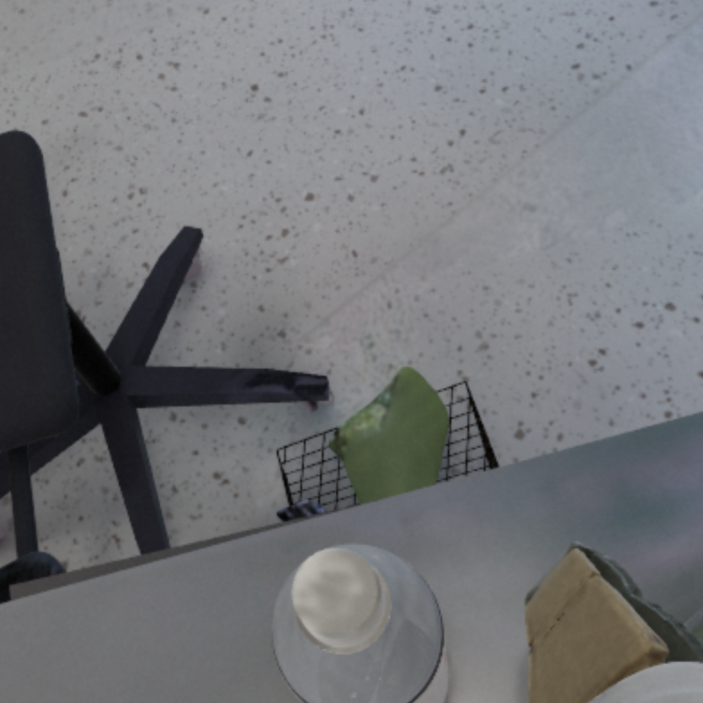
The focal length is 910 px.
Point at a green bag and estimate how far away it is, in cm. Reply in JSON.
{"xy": [414, 434], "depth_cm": 134.6}
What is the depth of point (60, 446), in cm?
140.1
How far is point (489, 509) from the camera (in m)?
0.492
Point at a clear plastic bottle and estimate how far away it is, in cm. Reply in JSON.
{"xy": [331, 601], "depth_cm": 28.8}
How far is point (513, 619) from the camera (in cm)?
46.5
